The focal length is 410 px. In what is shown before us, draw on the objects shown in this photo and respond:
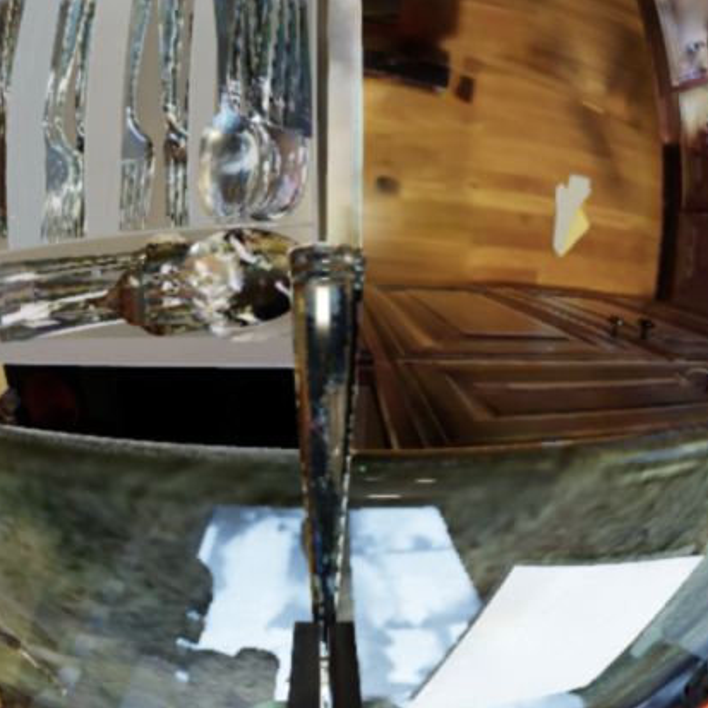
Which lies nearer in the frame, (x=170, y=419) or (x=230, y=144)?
(x=230, y=144)

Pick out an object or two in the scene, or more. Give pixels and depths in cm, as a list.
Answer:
- cabinet door (683, 71): 71.1 cm
- white paper sheet (583, 606): 17.0 cm

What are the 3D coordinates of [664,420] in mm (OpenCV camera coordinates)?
(211, 45, 218)

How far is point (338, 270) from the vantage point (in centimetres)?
8.0

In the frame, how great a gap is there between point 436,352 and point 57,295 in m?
0.321

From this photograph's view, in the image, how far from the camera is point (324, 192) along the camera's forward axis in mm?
250

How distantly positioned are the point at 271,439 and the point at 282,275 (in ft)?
0.420

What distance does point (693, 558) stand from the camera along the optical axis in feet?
0.551

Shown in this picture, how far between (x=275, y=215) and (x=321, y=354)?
0.159m

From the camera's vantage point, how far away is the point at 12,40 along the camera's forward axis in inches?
6.55

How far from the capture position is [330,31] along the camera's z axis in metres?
0.162

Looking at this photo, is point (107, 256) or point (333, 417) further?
point (107, 256)

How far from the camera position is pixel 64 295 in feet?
0.772

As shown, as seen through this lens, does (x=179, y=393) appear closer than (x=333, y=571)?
No

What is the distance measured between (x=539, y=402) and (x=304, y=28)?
0.974 ft

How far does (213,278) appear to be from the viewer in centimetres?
23.0

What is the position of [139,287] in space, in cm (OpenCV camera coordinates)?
(-12.9, -4.1, 22.1)

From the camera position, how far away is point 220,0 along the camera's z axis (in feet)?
0.586
